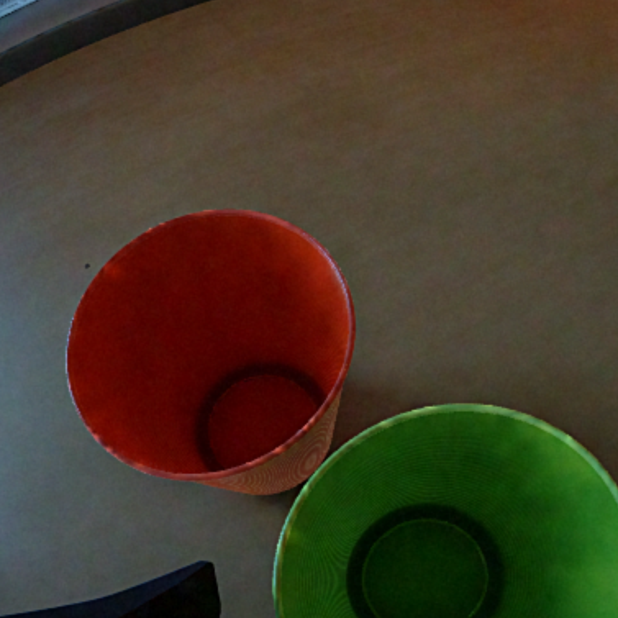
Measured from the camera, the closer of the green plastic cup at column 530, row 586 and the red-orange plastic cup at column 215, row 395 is the green plastic cup.
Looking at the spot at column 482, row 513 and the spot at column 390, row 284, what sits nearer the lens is the spot at column 482, row 513.
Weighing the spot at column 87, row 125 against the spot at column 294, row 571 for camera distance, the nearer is the spot at column 294, row 571.
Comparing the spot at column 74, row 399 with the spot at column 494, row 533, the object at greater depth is the spot at column 494, row 533.
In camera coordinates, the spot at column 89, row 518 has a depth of 175 mm.
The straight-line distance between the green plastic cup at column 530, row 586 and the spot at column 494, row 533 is 28 mm.
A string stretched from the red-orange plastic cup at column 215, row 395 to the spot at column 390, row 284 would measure 90 mm.
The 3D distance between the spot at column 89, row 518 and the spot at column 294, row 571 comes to 117 mm.
